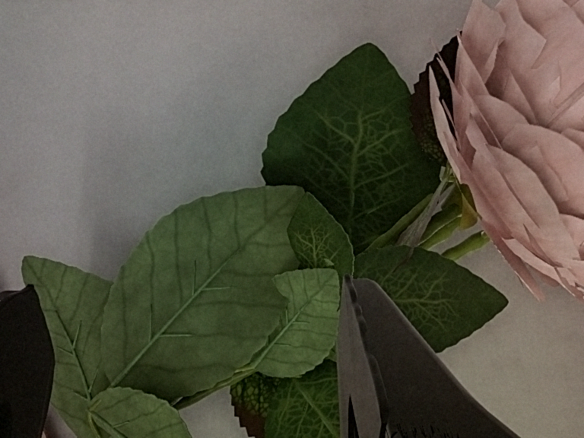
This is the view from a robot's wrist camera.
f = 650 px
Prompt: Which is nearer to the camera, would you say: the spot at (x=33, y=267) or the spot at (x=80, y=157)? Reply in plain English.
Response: Between the spot at (x=33, y=267) and the spot at (x=80, y=157), the lens is nearest to the spot at (x=33, y=267).

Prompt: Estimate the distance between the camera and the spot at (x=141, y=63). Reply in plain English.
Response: The depth of the spot at (x=141, y=63) is 7.9 inches.

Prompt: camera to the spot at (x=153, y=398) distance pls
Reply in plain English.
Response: The camera sees the spot at (x=153, y=398) at a depth of 5.3 inches.

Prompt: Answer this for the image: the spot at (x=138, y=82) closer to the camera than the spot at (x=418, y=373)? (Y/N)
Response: N.

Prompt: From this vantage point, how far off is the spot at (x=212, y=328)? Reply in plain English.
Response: The picture puts the spot at (x=212, y=328) at a depth of 5.5 inches.

